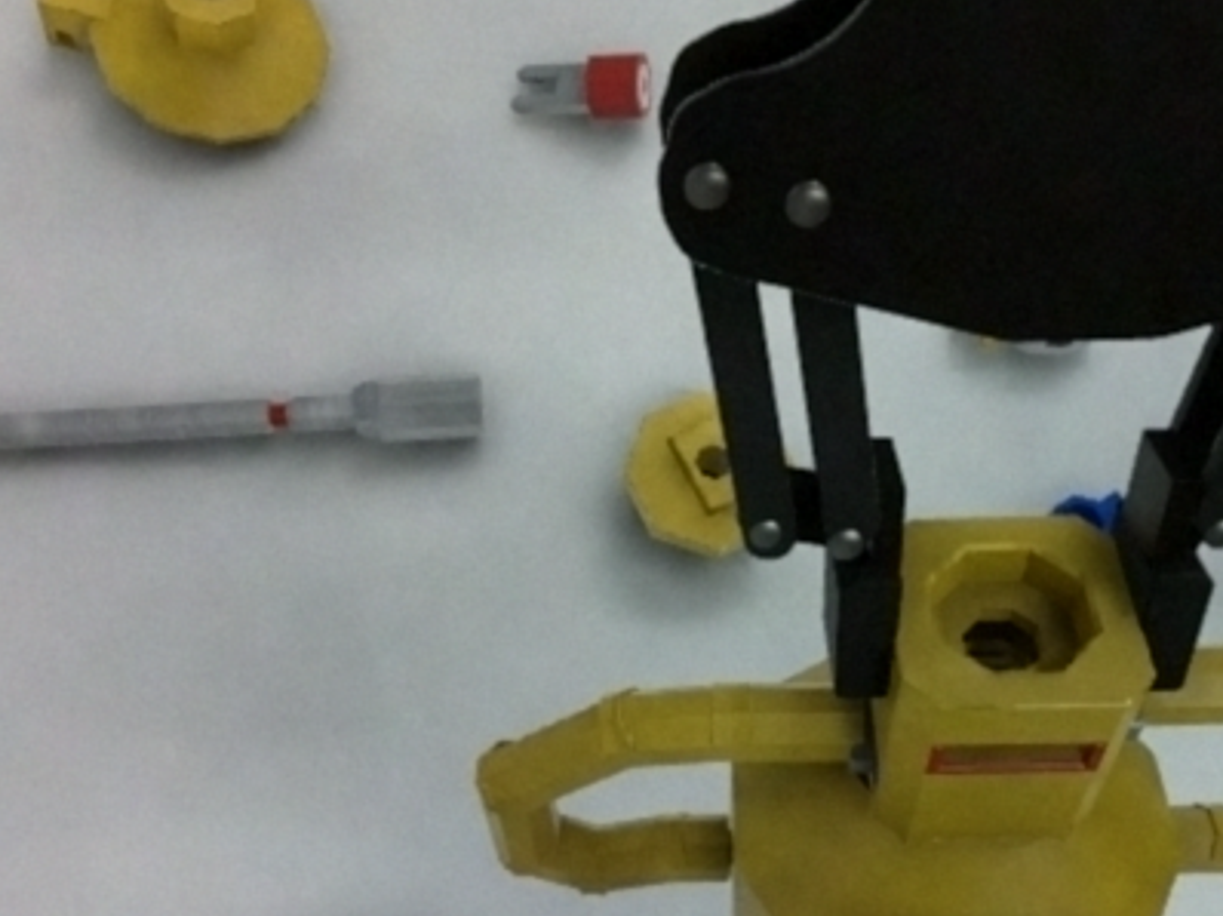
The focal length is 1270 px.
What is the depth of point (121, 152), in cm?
41.2
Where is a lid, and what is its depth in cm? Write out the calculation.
Location: (182, 38)
Endpoints: (101, 68), (316, 15)
Size in pixels = sqrt((316 - 101)**2 + (68 - 15)**2) = 221 px
Actual size ~ 7.1 cm
Distance = focal length * actual size / size in pixels = 1270 * 7.1 / 221 = 40.8 cm
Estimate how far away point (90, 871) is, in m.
0.345
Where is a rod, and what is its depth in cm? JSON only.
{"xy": [407, 416], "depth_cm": 37.8}
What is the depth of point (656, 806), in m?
0.367
